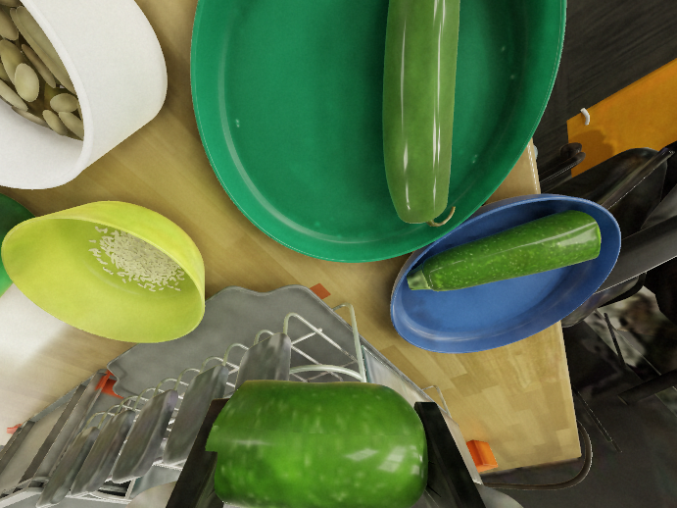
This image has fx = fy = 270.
Out of the yellow bowl @ [38, 250] and the pumpkin seeds @ [7, 50], which one is the farther away?
=> The yellow bowl.
depth of the white mug @ [2, 138]
(Unit: inches)
=> Roughly 4.4 inches.
Determine whether the zucchini @ [489, 255] is narrower than 3 inches.
=> Yes.
